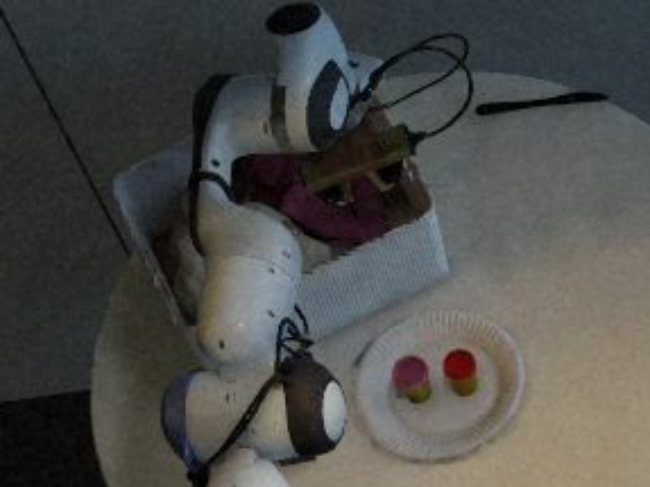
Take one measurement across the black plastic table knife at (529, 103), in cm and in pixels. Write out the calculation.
True span: about 18.3 cm
Opposite edges: (475, 110), (606, 95)
Span in pixels = sqrt((606 - 475)^2 + (110 - 95)^2) = 132 px
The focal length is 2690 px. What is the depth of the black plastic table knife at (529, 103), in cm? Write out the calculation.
Distance = focal length * true span / span in pixels = 2690 * 18.3 / 132 = 372.9 cm
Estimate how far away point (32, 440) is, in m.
5.037
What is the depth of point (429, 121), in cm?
381.7
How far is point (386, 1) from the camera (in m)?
4.075
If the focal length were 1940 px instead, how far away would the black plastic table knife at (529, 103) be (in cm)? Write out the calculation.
Distance = focal length * true span / span in pixels = 1940 * 18.3 / 132 = 269.0 cm
